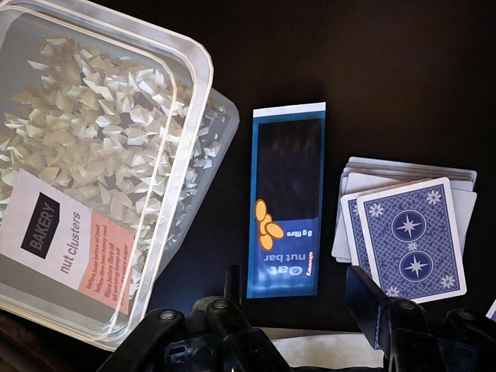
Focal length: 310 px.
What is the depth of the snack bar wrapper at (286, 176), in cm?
22.4
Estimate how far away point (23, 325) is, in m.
0.260
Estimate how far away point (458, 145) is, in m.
0.215
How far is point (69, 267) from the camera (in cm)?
16.6
